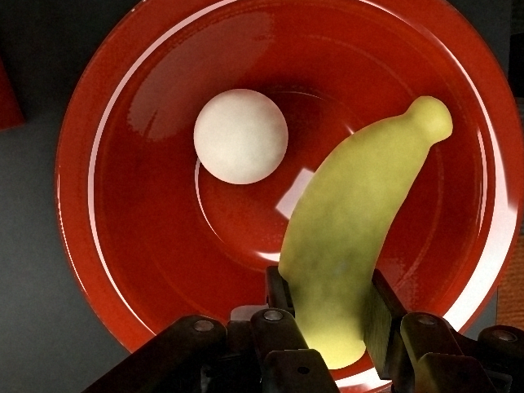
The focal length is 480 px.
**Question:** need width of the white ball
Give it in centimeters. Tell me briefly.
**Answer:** roughly 3.8 cm

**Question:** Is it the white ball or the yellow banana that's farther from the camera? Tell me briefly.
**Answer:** That would be the white ball.

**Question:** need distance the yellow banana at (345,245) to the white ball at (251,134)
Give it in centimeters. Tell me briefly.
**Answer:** About 6.3 cm.

